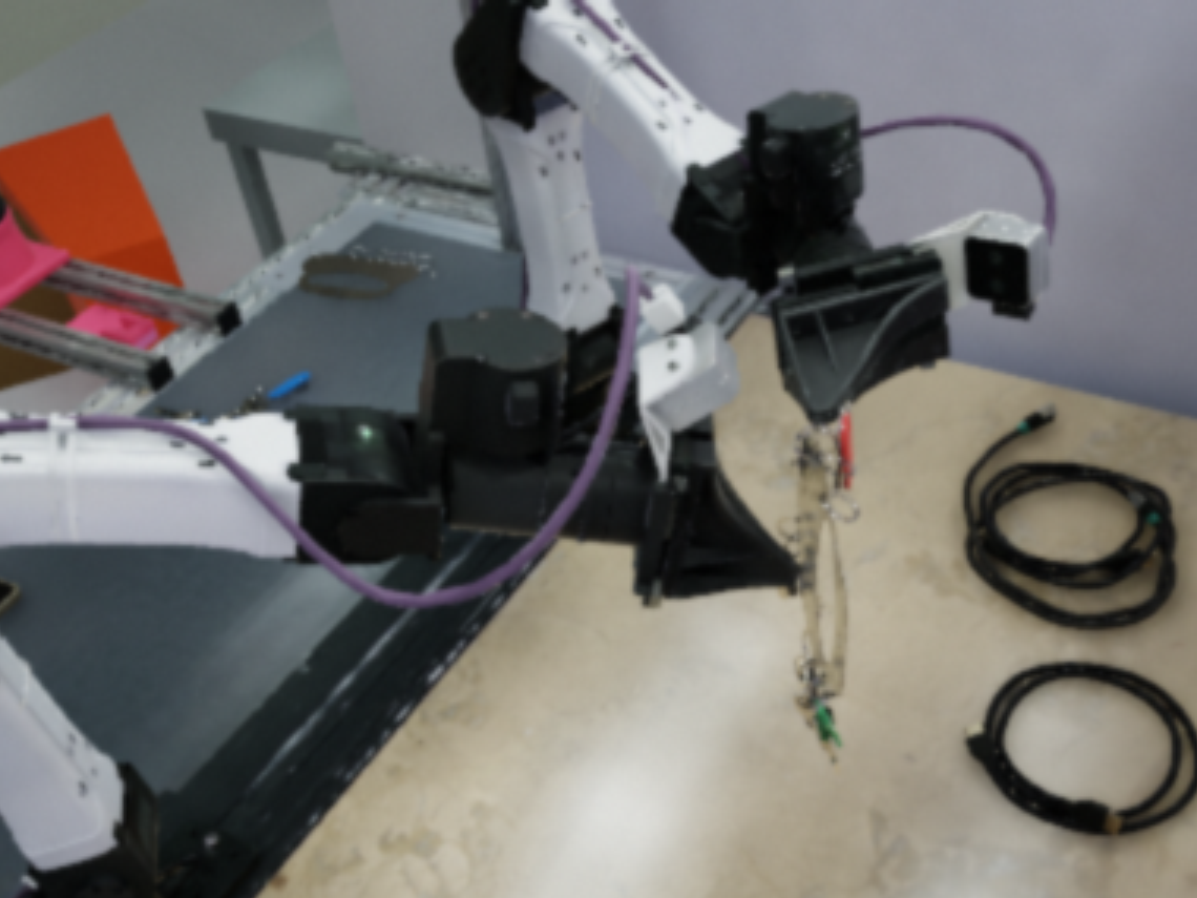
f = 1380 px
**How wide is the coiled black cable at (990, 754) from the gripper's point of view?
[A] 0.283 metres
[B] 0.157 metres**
B

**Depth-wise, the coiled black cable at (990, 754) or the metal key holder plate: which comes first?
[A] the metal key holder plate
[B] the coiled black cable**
A

